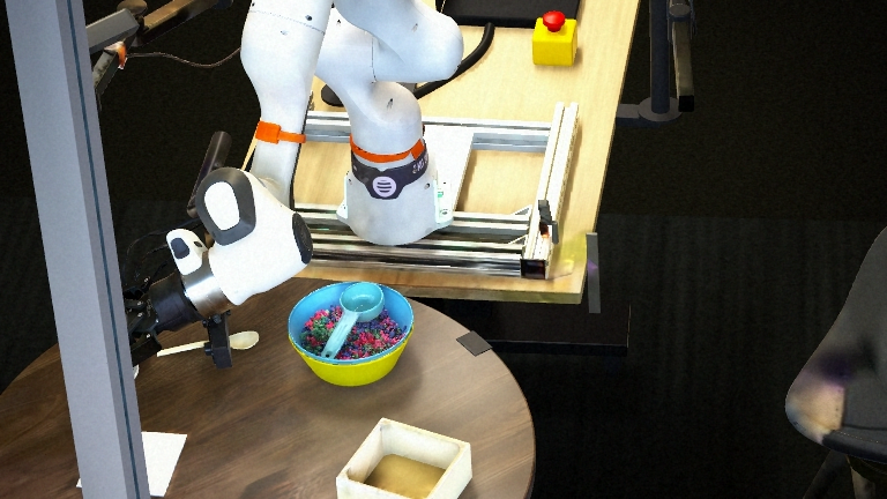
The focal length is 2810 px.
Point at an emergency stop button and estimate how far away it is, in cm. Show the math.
Location: (561, 43)
Edge pixels: (553, 65), (556, 11)
Span in pixels = √((556 − 553)² + (65 − 11)²) = 54 px
Actual span ≈ 9.3 cm
Depth = focal length × actual span ÷ span in pixels = 2810 × 9.3 ÷ 54 = 483.9 cm
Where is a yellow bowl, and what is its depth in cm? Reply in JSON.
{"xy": [334, 377], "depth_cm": 384.4}
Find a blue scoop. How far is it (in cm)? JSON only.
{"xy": [366, 307], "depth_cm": 392.0}
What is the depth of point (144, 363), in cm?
393.7
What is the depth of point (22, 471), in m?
3.770
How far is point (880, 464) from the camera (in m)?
4.663
